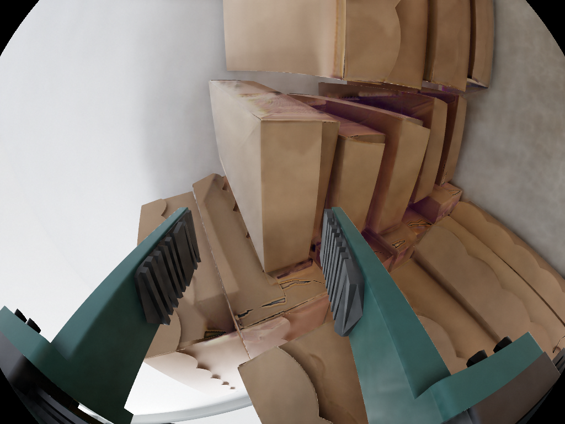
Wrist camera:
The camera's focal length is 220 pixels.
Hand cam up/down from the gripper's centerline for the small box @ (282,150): up
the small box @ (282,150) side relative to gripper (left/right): right
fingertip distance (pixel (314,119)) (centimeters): 6.3
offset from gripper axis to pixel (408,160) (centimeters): 10.8 to the right and 2.3 up
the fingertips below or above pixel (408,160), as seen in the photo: below
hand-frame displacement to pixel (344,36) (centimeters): 3.5 to the right, 8.4 up and 0.8 forward
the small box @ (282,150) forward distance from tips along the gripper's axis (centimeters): 1.8
